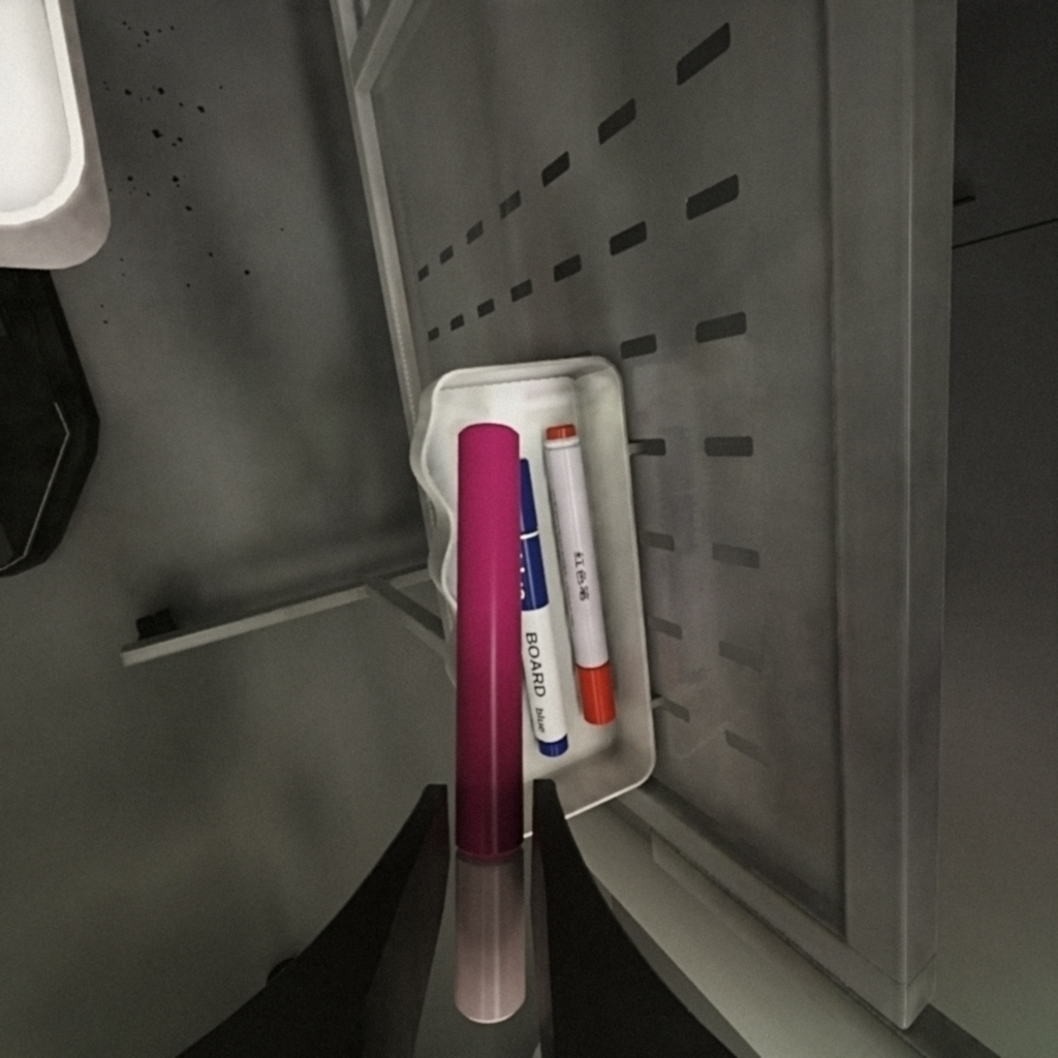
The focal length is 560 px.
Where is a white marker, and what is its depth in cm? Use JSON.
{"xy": [585, 617], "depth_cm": 25.4}
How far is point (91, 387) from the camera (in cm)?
62.9
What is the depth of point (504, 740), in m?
0.121
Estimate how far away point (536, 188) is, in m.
0.252
